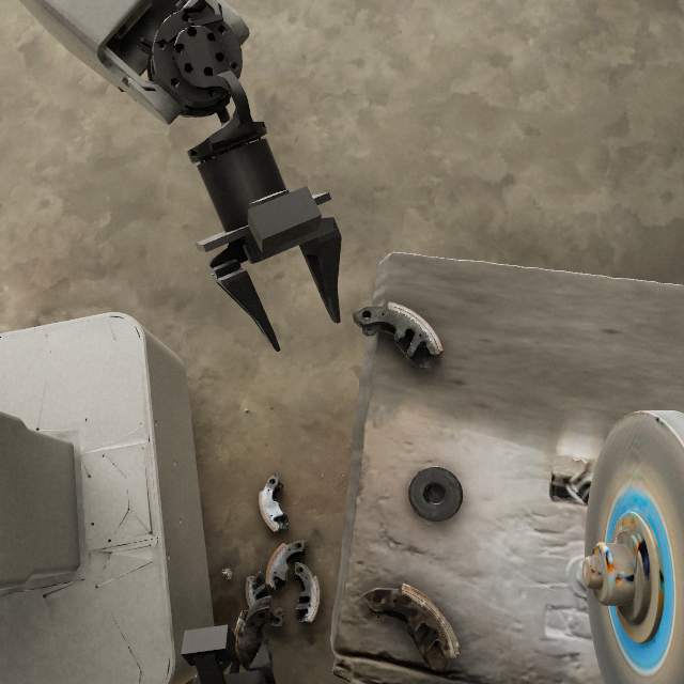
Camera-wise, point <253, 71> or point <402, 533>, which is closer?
Point <402, 533>
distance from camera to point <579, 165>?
1197 mm
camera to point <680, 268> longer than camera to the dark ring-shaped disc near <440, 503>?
Yes
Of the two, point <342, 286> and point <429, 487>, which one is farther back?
Point <342, 286>
